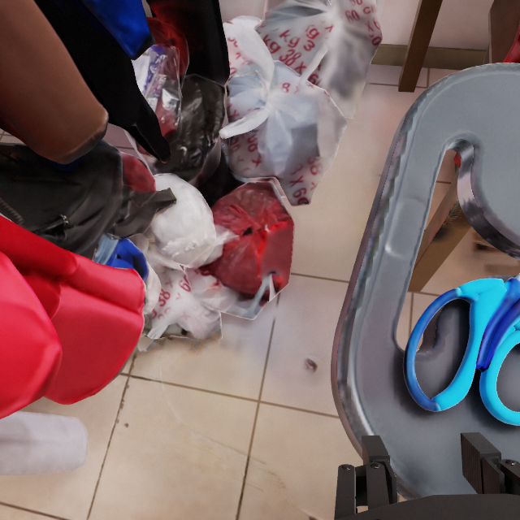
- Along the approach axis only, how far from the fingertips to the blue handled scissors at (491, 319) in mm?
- 42 millimeters
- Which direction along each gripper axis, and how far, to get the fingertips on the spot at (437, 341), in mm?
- 23 millimeters to the right, then 39 millimeters up, then 52 millimeters forward
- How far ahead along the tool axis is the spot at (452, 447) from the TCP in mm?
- 30 millimeters
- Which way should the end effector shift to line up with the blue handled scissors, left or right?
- Right
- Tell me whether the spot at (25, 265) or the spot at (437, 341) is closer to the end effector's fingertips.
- The spot at (437, 341)
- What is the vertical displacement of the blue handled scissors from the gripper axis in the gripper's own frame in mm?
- 53 millimeters up
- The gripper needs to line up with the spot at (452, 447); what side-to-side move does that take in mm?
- 24 millimeters to the right
